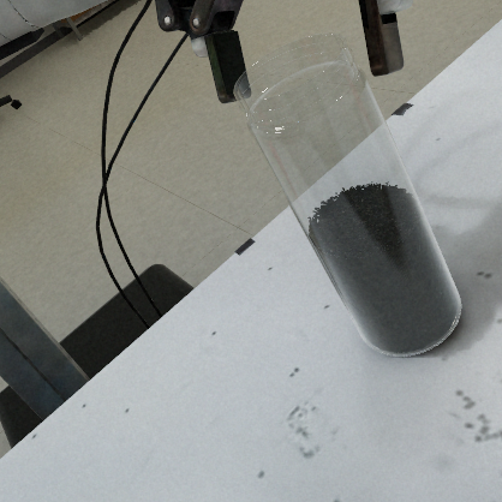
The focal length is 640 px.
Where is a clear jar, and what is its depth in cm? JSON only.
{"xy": [369, 210], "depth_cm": 31.8}
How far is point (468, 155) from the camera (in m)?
0.498
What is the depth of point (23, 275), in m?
1.929
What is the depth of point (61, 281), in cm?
179.1
